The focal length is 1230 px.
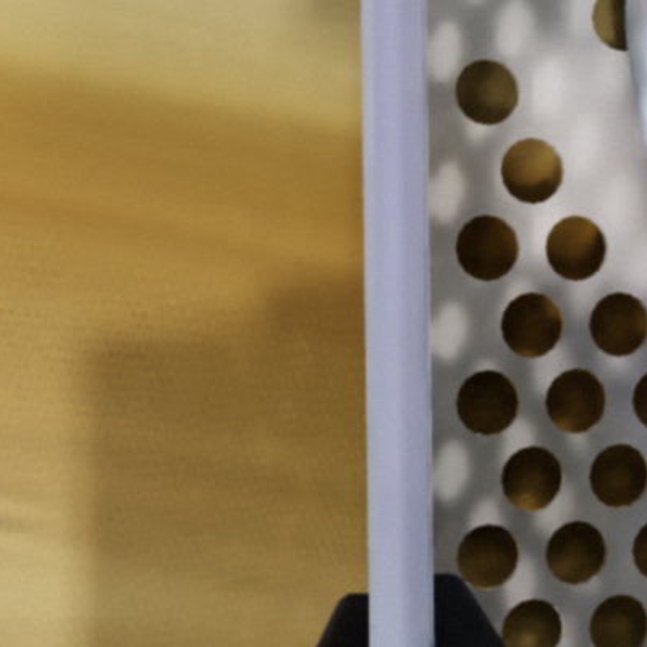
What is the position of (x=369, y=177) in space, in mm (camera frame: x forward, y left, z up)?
(95, -4, 11)

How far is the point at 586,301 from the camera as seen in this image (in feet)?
0.608

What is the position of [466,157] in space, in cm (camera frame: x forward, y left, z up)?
(18.2, -2.1, 2.5)

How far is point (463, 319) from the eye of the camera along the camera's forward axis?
18.3 cm

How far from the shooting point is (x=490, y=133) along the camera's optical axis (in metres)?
0.183

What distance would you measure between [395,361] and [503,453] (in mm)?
94

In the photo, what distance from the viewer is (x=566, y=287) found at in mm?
185

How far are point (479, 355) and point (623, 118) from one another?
0.139 feet

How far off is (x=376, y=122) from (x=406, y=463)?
26mm

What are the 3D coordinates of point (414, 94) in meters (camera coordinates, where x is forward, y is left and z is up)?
(0.094, -0.007, 0.018)

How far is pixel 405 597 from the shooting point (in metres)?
0.095

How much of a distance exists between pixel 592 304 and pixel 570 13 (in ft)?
0.145

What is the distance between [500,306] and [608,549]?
0.041 meters

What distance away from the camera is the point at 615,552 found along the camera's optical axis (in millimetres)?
187

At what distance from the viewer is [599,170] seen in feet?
0.608

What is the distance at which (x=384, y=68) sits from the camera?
94mm

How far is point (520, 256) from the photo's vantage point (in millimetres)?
184

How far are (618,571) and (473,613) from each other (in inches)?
3.43
